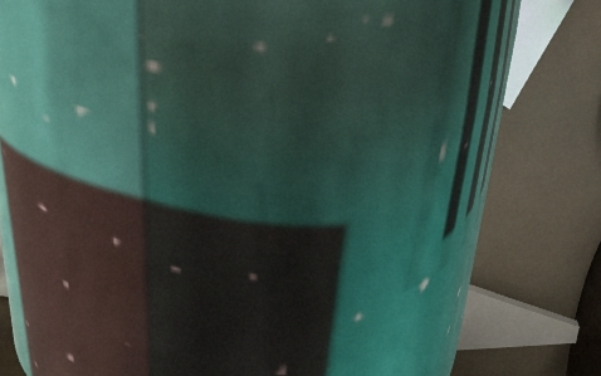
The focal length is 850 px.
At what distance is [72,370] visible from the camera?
100 millimetres

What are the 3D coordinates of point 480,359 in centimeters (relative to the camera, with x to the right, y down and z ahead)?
(3.9, 3.7, 19.0)

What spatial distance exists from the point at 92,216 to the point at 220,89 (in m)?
0.022

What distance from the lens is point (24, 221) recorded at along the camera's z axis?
0.091 meters

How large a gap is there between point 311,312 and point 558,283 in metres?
0.104

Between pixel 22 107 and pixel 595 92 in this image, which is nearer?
pixel 22 107

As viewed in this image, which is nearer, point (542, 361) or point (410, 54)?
point (410, 54)

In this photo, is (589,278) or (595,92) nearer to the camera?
(595,92)

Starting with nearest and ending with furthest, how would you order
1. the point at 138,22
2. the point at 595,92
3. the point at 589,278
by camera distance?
the point at 138,22 → the point at 595,92 → the point at 589,278

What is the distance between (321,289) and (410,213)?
0.011m

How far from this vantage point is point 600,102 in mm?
151

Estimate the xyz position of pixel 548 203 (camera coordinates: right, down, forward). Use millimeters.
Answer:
(47, 3, 164)

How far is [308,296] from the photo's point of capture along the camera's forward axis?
84 millimetres

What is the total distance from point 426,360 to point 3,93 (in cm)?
5.6

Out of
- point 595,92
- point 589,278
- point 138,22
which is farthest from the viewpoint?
point 589,278

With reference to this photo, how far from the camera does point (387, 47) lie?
7.0 cm

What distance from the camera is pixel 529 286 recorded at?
0.177 meters

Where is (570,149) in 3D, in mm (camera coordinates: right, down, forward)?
(49, -7, 157)

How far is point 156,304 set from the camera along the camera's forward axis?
8.8 centimetres

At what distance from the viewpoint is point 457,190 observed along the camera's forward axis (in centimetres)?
8.7

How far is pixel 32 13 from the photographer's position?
0.074 meters

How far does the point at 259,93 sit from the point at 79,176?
0.073 feet
